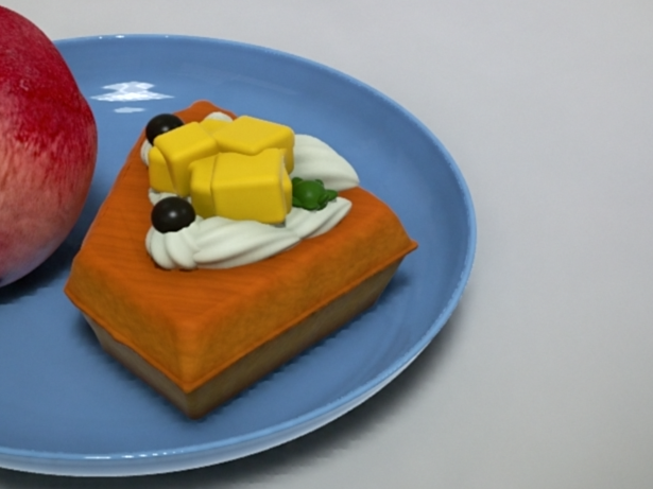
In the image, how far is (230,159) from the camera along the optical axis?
0.334 metres

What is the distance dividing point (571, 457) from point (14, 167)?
0.536 ft

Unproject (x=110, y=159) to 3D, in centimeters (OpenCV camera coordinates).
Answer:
(-7.2, -2.8, 42.9)

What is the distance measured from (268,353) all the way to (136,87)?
14.7 centimetres

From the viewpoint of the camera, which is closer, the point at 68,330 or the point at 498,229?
the point at 68,330

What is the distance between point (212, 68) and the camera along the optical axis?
446 mm

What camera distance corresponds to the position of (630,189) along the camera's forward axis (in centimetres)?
43.3

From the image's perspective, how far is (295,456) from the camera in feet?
1.084

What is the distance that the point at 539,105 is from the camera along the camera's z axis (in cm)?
47.4

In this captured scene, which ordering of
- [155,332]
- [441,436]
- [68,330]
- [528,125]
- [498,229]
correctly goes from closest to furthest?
[155,332]
[441,436]
[68,330]
[498,229]
[528,125]

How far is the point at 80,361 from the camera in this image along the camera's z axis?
35.1 centimetres

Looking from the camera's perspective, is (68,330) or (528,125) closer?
(68,330)

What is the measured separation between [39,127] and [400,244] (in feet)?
0.333

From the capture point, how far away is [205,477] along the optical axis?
0.323 m

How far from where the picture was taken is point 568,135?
45.9 centimetres

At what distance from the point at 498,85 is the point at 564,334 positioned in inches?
5.56

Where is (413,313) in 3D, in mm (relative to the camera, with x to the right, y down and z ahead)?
(24, 19, 362)

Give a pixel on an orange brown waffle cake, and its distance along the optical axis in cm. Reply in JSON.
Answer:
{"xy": [238, 299], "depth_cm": 31.9}
